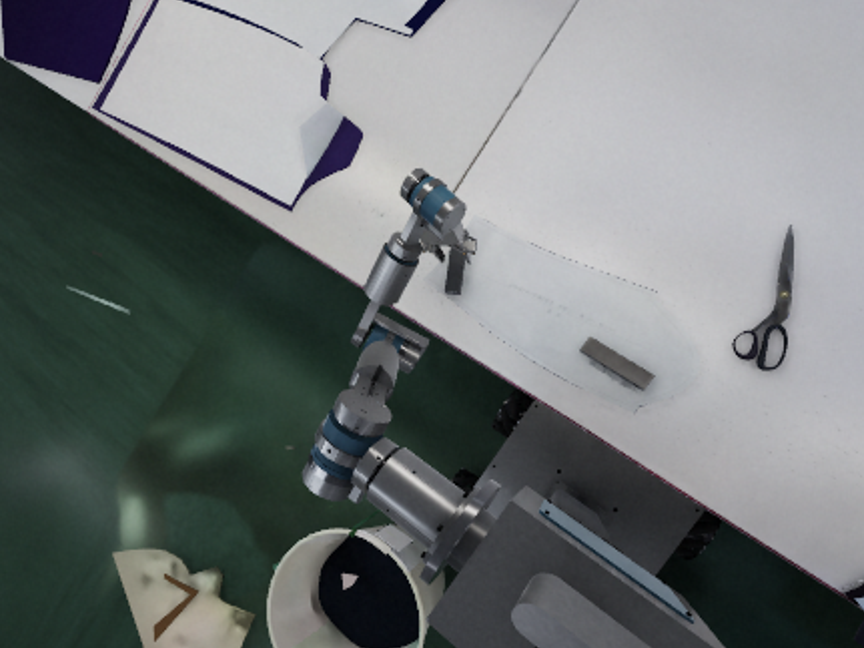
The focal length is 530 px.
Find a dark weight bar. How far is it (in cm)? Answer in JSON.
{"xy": [600, 350], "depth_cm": 111.3}
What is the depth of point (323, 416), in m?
2.26
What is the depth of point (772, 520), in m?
1.00
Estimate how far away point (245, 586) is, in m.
2.29
